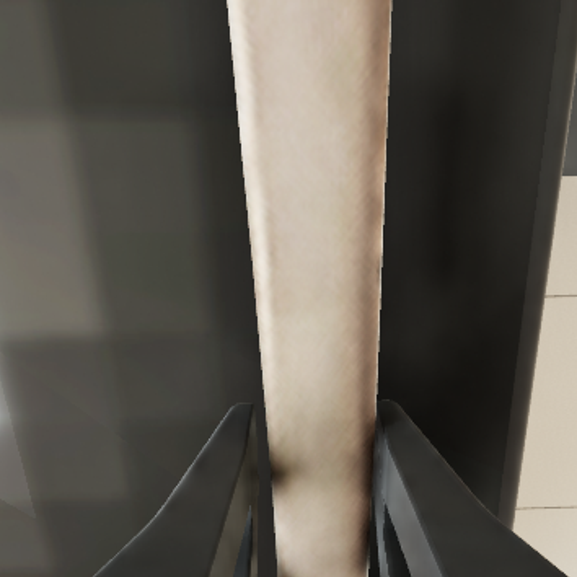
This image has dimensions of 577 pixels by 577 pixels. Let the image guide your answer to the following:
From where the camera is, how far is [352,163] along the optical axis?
76mm

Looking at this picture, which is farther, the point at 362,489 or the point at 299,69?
the point at 362,489

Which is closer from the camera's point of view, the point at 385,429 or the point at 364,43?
the point at 364,43

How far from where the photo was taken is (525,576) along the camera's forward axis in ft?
0.209

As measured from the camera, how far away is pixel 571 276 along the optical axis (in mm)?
1126

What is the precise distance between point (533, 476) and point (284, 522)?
4.384ft

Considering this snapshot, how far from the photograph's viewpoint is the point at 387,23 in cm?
7.0

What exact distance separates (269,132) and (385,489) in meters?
0.050

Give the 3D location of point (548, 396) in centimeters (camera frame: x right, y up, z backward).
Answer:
(44.4, -18.4, -123.5)

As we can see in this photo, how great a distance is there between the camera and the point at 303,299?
82mm

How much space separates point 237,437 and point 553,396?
4.069 ft

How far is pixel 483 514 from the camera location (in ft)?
0.243

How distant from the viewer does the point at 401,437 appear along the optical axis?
0.093 metres

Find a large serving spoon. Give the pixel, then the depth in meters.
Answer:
(317,409), 0.090 meters

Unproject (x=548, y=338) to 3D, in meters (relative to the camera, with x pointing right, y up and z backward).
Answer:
(0.425, -0.081, -1.180)

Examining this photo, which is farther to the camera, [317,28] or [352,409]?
[352,409]

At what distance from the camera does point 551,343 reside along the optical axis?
1184mm
